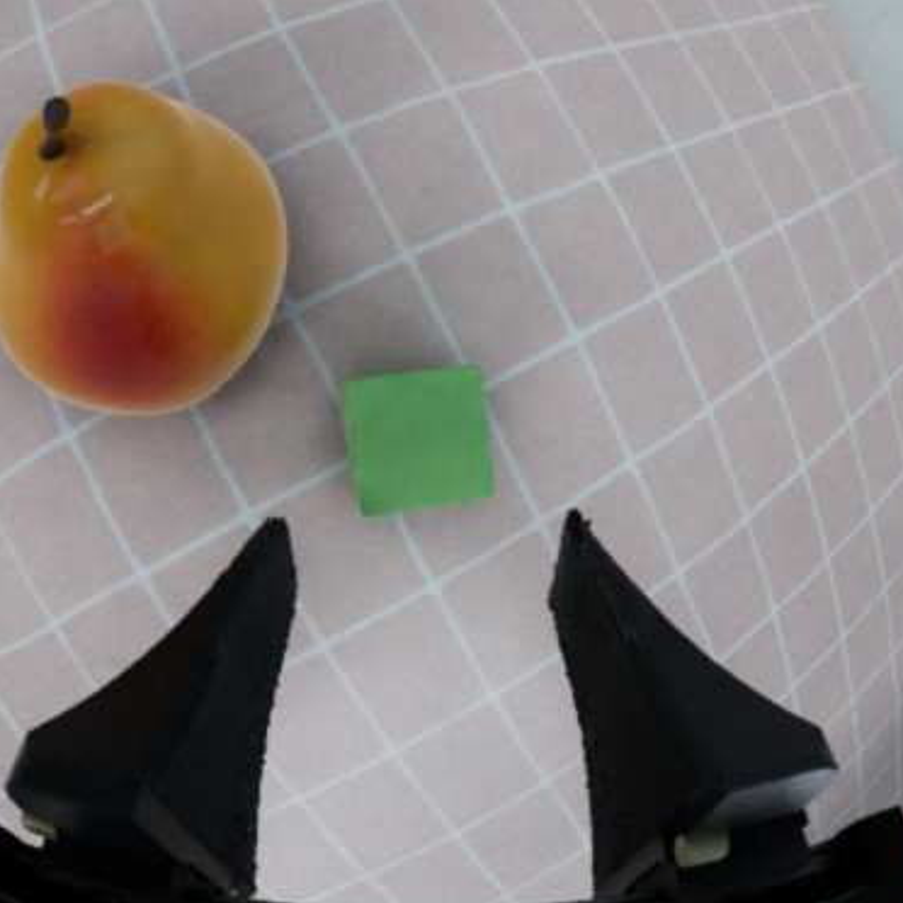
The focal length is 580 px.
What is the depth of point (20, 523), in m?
0.149
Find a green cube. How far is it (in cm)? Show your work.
Pixel: (440, 426)
Edge pixels: (344, 449), (487, 431)
Size in pixels = sqrt((487 - 344)**2 + (449 - 431)**2) = 144 px
True size ~ 3.7 cm
Depth = focal length * true size / size in pixels = 580 * 3.7 / 144 = 14.9 cm
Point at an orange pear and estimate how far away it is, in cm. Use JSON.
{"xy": [151, 197], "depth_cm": 8.7}
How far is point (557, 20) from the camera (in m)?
0.184
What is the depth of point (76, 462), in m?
0.153
